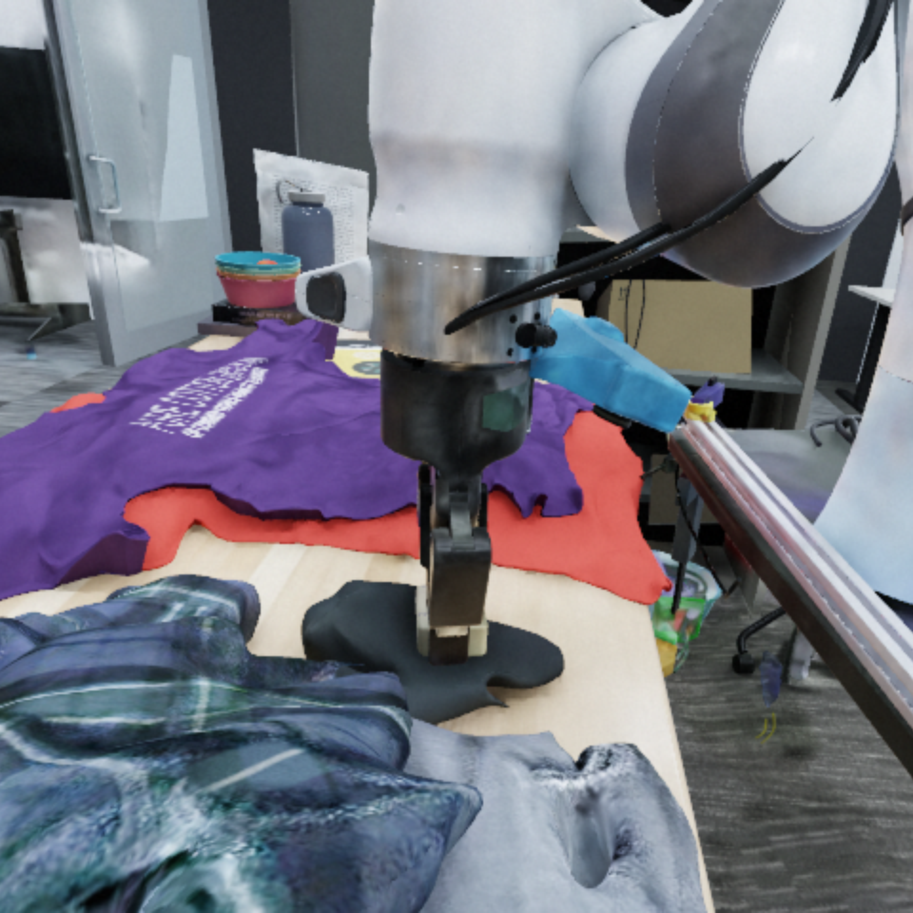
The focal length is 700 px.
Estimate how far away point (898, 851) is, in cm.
149.2
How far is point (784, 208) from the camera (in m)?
0.233
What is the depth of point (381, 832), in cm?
16.5
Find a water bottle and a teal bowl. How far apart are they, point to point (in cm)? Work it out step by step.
Water bottle: at (305, 234), depth ≈ 118.6 cm
Teal bowl: at (248, 259), depth ≈ 111.8 cm
Difference in the image plane ≈ 9.3 cm
Depth difference = 118.6 − 111.8 = 6.8 cm
Total distance = √(difference in the image plane² + depth difference²) = √(9.3² + 6.8²) = 11.5 cm
